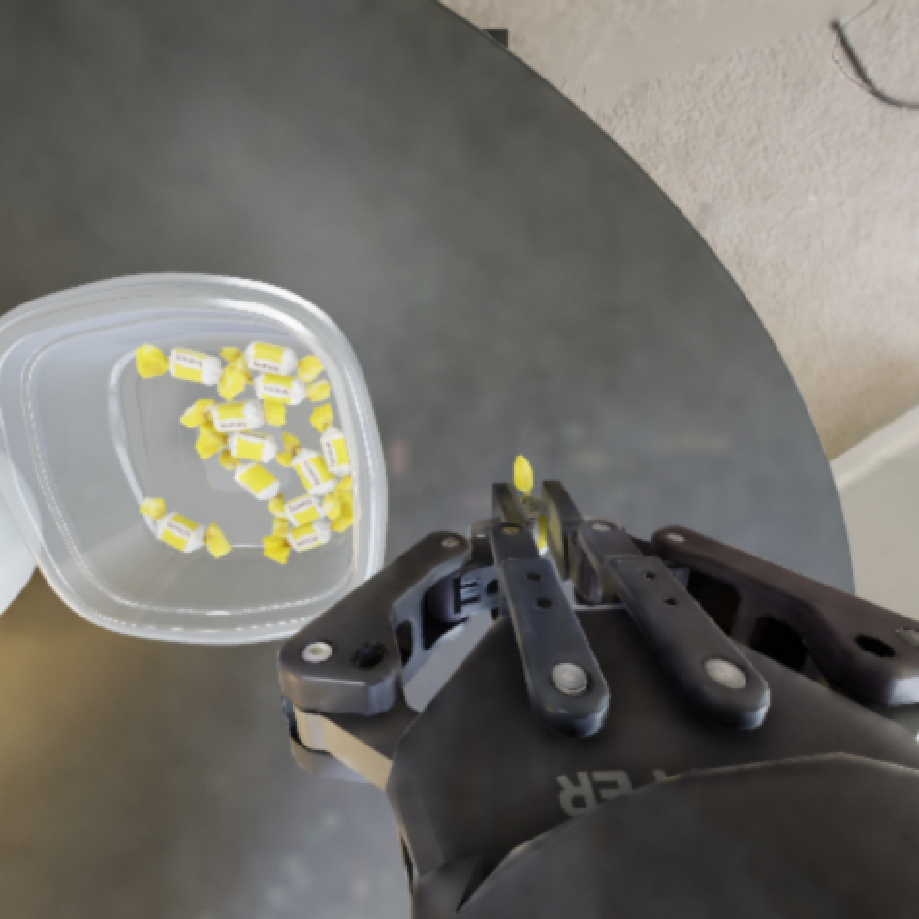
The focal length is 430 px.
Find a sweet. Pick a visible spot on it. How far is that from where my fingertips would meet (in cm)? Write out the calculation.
Where the fingertips would meet: at (528, 506), depth ≈ 17.1 cm
Sweet: at (194, 415), depth ≈ 22.9 cm
Forward = object depth - fingertip depth = 22.9 - 17.1 = 5.8 cm
Right of the fingertips ≈ -16.6 cm
Down from the fingertips ≈ -4.2 cm
Straight-line distance = sqrt(forward^2 + right^2 + down^2) = sqrt(5.8^2 + (-16.6)^2 + (-4.2)^2) = 18.1 cm
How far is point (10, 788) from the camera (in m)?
0.336
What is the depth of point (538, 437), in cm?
24.5
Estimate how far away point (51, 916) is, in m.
0.388
